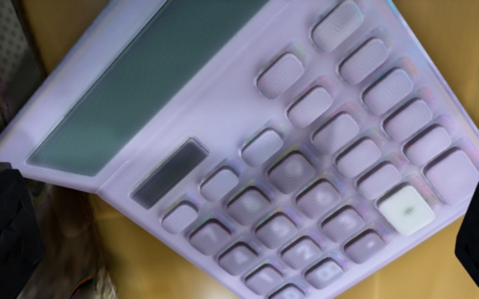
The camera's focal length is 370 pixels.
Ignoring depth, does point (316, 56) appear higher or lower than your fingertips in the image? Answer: Point (316, 56) is higher in the image.
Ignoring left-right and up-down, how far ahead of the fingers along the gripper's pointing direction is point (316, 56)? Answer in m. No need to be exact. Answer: Roughly 0.05 metres ahead of the tips.
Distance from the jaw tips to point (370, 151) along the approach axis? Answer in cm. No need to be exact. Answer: About 5 centimetres, forward only.
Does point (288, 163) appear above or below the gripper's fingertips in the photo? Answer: Point (288, 163) appears above the gripper's fingertips in the photo.
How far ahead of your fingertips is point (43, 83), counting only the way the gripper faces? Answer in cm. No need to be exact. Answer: Point (43, 83) is 3 centimetres ahead.
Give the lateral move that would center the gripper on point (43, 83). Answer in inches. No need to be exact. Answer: Just about 2 inches to the left.
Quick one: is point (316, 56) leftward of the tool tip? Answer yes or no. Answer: no
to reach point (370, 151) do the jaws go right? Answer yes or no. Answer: yes
